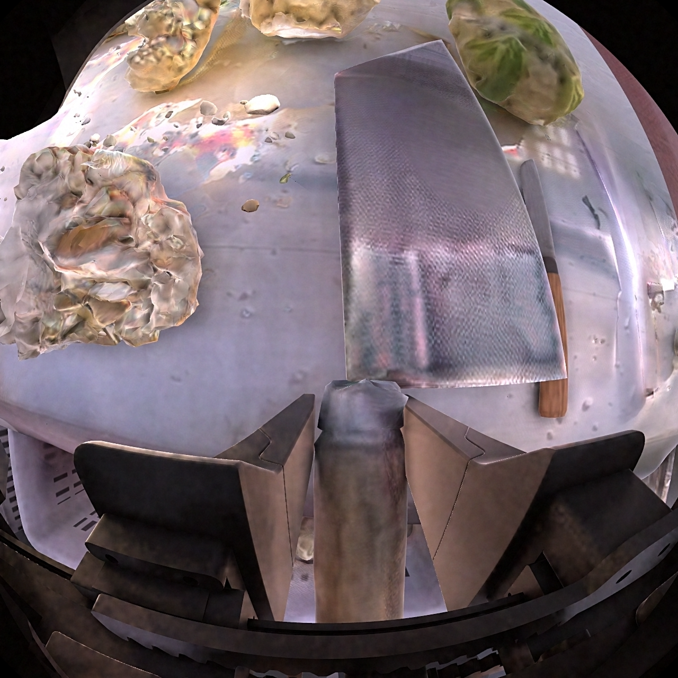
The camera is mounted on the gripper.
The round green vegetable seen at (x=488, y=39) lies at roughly 14.4 cm from the camera.
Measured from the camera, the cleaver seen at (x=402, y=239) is 11.6 cm away.
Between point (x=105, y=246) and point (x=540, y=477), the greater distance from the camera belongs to point (x=105, y=246).
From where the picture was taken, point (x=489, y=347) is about 11.2 cm away.
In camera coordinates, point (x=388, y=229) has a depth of 11.6 cm.
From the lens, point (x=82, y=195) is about 10.8 cm away.
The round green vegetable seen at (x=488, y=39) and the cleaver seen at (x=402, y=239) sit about 20.6 cm from each other.
